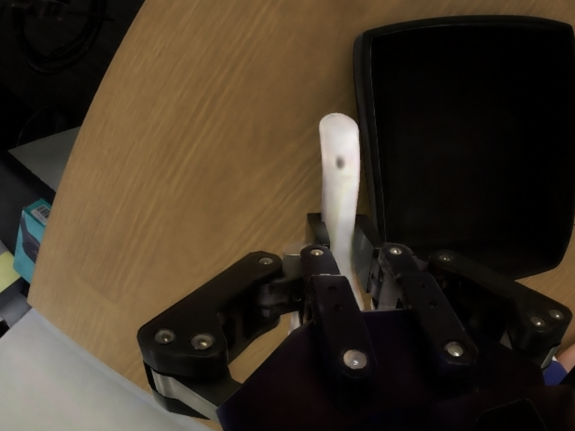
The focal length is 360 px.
How much distance lies between the point at [298, 0] and the point at [17, 9], point to point?
A. 60.2 cm B. 31.9 cm C. 113.6 cm
B
Find the distance between the point at [163, 150] and the point at [9, 340].
A. 16.8 cm B. 25.7 cm C. 11.0 cm D. 39.3 cm
D
The point at [9, 340] is less than 64 cm from camera, true?
A. No B. Yes
B
Pick the farther one: the point at [157, 132] or the point at [330, 148].
A. the point at [330, 148] B. the point at [157, 132]
B
Calculate the distance from the point at [157, 132] to the point at [330, 148].
A. 3.6 cm B. 16.8 cm C. 7.8 cm D. 36.2 cm
B
Please report the distance between the lens and the point at [17, 9].
A. 51.8 cm B. 26.7 cm
B
